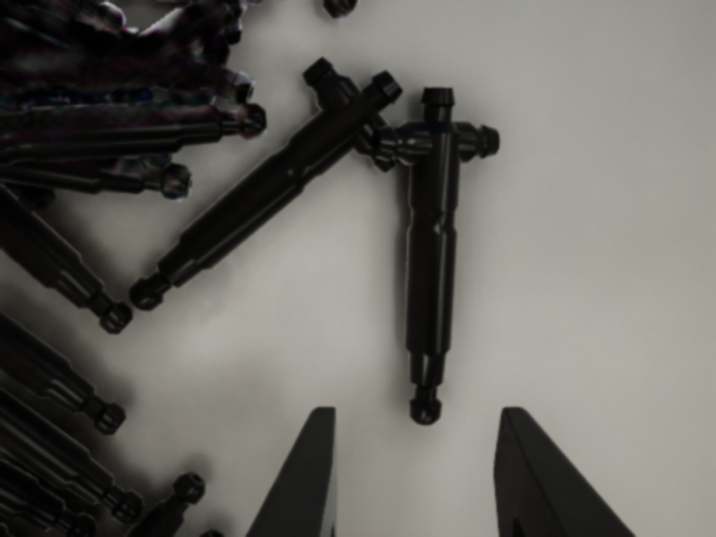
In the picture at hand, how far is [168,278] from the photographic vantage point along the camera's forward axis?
0.458 feet

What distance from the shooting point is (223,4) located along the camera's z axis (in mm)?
129

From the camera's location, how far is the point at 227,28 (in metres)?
0.133

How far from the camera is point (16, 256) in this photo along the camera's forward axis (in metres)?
0.139

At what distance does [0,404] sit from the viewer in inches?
5.64

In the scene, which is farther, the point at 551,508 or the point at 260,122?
the point at 260,122

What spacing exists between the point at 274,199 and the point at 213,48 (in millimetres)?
26

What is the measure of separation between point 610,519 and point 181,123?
8.2 cm

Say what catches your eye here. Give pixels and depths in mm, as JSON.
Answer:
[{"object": "loose black connector", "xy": [431, 239], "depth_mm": 136}]

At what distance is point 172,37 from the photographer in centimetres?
12.9

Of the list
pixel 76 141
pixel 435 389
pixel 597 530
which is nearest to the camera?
pixel 597 530

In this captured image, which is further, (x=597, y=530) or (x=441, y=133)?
(x=441, y=133)

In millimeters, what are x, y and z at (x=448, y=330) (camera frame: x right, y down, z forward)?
(15, 11, 141)

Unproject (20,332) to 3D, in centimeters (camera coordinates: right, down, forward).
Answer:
(-5.8, 1.1, 14.4)

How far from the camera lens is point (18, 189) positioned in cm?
13.0

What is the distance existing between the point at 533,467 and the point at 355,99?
65 millimetres

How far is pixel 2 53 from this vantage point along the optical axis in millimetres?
127
